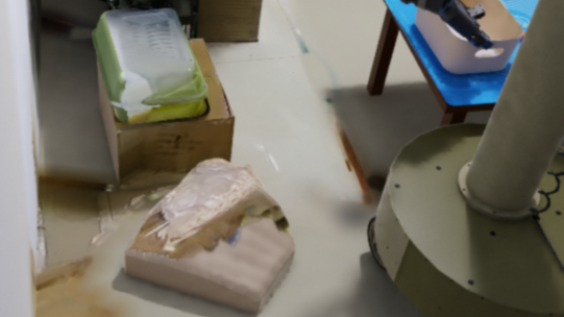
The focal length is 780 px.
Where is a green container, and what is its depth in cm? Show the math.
Pixel: (152, 76)
Endpoints: (102, 76), (192, 51)
Size in pixels = sqrt((192 - 102)^2 + (76 - 51)^2) = 93 px
Physical size: about 25.4 cm
Distance = focal length * physical size / size in pixels = 780 * 25.4 / 93 = 213.0 cm
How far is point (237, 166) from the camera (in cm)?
209.3
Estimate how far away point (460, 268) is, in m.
1.671
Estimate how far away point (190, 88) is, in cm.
205.5
